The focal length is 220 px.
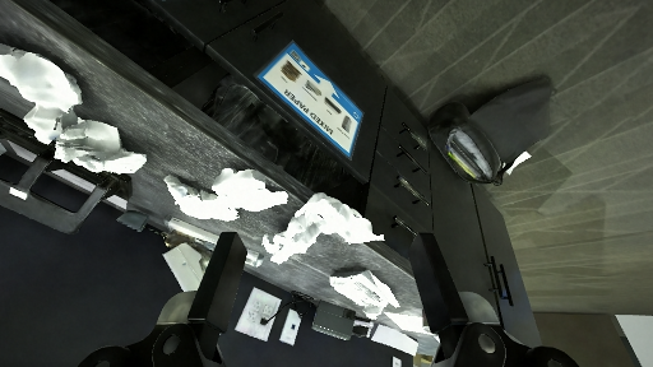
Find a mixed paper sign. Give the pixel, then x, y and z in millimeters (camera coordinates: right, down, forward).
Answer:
(337,100), at (31, -240, 629)

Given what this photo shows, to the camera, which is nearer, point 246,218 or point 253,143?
point 246,218

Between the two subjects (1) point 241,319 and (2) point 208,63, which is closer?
(2) point 208,63

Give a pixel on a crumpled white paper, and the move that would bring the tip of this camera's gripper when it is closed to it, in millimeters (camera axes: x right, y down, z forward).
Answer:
(19, 70), offset (-367, -155, 142)

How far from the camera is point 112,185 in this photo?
48.4 centimetres

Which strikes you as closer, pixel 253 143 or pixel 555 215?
pixel 253 143

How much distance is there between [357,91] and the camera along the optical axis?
29.23 inches

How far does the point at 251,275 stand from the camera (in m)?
0.890

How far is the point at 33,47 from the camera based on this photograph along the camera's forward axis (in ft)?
0.953

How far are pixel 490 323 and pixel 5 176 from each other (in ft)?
3.494

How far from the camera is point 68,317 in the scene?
0.570 metres

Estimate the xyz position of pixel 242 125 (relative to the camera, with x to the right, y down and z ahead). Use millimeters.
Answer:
(-294, -205, 772)

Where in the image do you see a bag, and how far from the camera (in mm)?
(487, 130), 926 mm

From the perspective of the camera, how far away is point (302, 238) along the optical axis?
1.223 feet

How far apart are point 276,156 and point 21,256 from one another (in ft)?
2.374

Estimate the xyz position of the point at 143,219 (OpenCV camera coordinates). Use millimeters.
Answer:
(-518, 103, 620)

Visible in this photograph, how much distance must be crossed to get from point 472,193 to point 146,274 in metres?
1.428

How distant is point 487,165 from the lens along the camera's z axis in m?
0.998

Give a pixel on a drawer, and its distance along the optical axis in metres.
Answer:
(387, 180), 0.645 metres

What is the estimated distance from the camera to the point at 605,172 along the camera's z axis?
3.593 ft

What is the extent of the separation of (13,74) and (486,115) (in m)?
1.218
